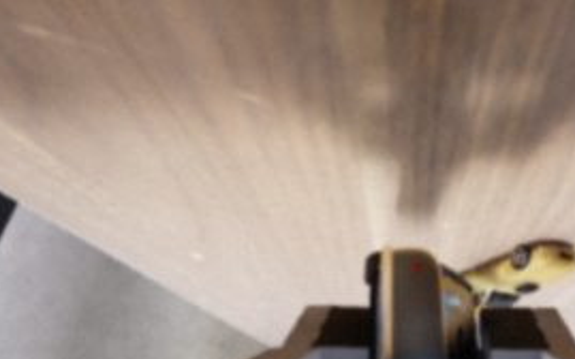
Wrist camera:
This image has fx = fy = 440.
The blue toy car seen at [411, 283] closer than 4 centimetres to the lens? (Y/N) N.
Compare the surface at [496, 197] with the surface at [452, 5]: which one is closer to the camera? The surface at [452, 5].
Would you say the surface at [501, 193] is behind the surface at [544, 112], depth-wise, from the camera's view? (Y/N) Y.
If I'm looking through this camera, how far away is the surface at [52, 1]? 8.9 centimetres.
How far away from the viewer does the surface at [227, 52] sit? 9.3 centimetres.
